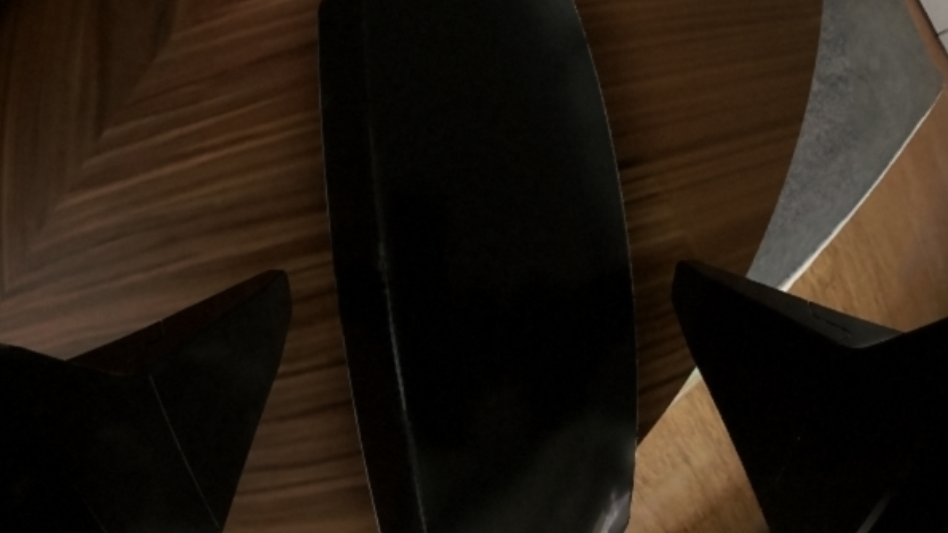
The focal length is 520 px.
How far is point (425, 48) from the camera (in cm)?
10.2
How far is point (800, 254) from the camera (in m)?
0.705
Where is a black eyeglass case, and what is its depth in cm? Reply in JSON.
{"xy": [493, 393], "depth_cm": 9.8}
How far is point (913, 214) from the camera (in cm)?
122.0
